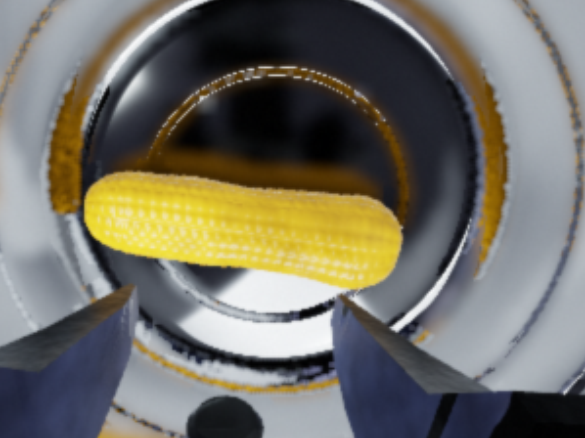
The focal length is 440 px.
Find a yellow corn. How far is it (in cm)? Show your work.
Location: (306, 221)
Endpoints: (84, 211), (400, 247)
Apparent size = √((400 − 84)² + (247 − 211)²) = 318 px
Actual size ≈ 12.7 cm
Distance = focal length × actual size ÷ apparent size = 440 × 12.7 ÷ 318 = 17.6 cm
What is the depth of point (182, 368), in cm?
23.5
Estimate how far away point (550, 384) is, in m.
0.156
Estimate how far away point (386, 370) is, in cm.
10.1
